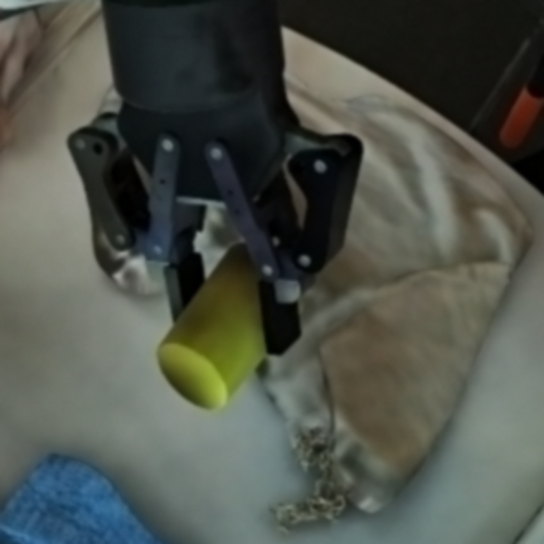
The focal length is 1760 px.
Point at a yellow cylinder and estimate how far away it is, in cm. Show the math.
Location: (203, 366)
Endpoints: (189, 302), (264, 356)
Span in pixels = sqrt((264 - 189)**2 + (356 - 302)**2) = 92 px
Real span ~ 4.1 cm
Distance from the camera = focal length * real span / span in pixels = 1760 * 4.1 / 92 = 78.4 cm
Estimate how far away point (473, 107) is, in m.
2.405
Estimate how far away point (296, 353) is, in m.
1.059
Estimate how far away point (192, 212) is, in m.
0.794
